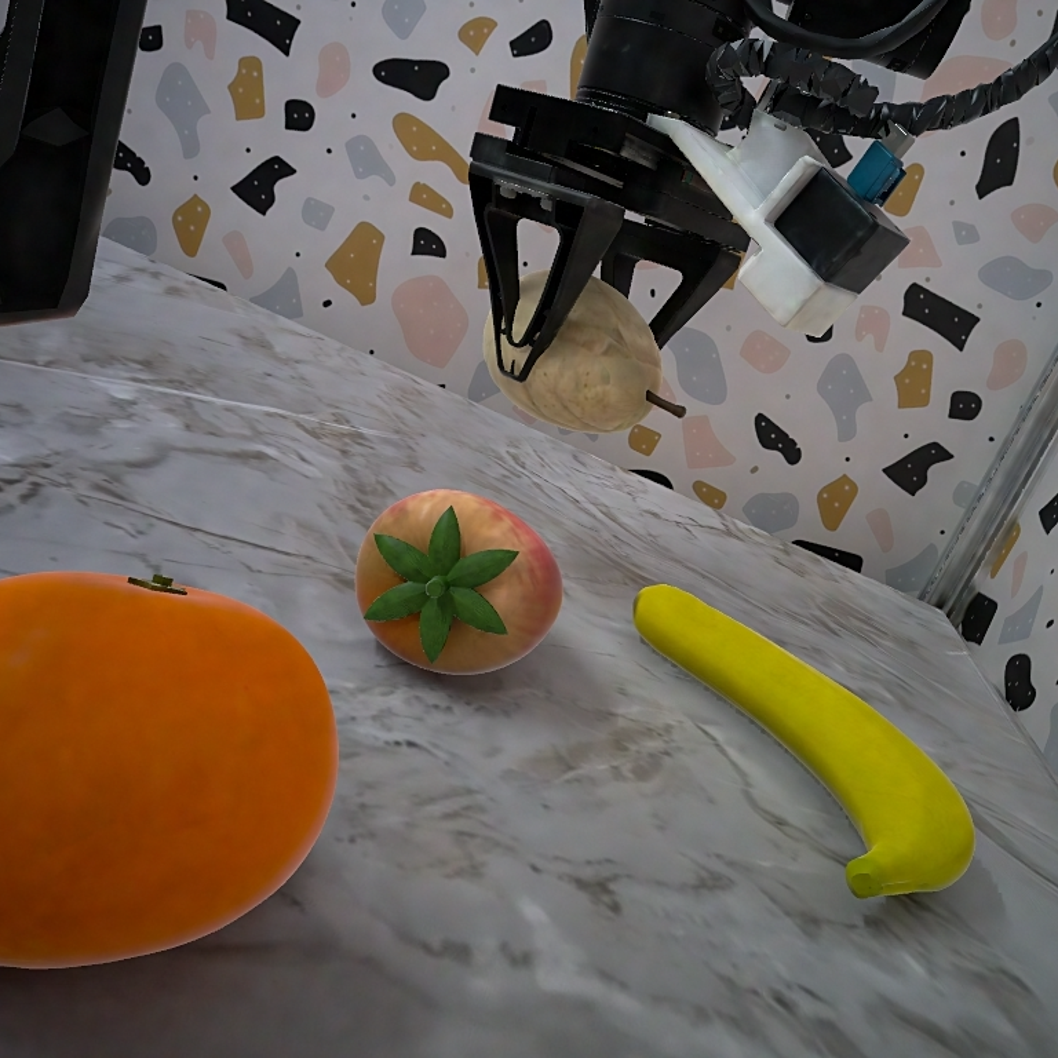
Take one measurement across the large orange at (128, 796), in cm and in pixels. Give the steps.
True span ~ 5.6 cm
Endpoints: (128, 575), (128, 958)
Apparent span = 958 - 575 = 383 px
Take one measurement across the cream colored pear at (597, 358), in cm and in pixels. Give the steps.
True span ~ 6.4 cm
Endpoints: (501, 391), (655, 340)
Apparent span = sqrt((655 - 501)**2 + (391 - 340)**2) = 162 px
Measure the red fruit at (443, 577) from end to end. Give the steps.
True span ~ 5.8 cm
Endpoints: (364, 538), (548, 630)
Apparent span = sqrt((548 - 364)**2 + (630 - 538)**2) = 206 px
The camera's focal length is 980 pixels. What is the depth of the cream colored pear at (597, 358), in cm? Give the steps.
Depth = focal length * true span / apparent span = 980 * 6.4 / 162 = 38.7 cm
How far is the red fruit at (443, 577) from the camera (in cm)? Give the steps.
Depth = focal length * true span / apparent span = 980 * 5.8 / 206 = 27.6 cm
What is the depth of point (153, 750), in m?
0.133
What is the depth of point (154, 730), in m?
0.134
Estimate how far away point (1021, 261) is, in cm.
65.1
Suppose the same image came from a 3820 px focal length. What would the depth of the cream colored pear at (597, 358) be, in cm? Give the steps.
Depth = focal length * true span / apparent span = 3820 * 6.4 / 162 = 150.9 cm
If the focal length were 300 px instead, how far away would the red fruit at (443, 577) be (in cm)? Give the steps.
Depth = focal length * true span / apparent span = 300 * 5.8 / 206 = 8.4 cm
